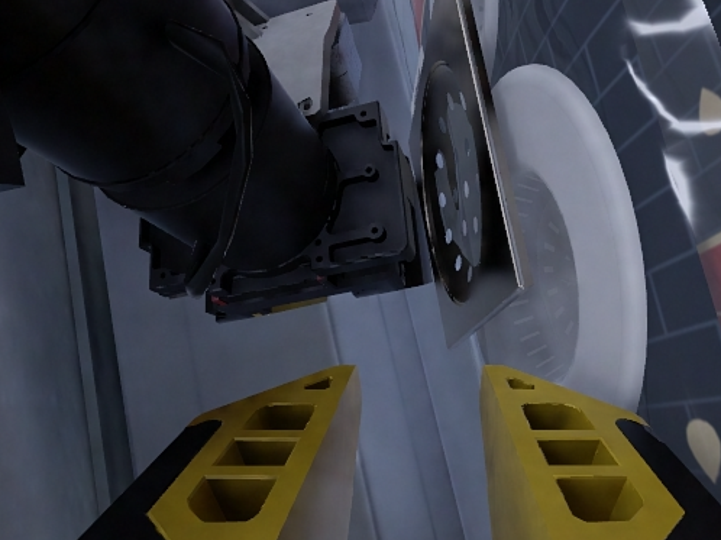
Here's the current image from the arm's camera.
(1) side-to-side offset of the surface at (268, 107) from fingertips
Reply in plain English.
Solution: From here, 1.5 inches left.
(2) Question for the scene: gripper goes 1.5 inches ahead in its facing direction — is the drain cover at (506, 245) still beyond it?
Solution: no
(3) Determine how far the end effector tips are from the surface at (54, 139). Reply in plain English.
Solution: 3.6 inches away.
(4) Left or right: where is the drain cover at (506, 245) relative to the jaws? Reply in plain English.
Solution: Pretty sure it's right.
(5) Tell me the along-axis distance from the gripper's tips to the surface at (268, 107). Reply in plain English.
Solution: 2.0 inches more.
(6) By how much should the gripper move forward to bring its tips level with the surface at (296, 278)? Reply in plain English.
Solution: Approx. 2.4 inches.
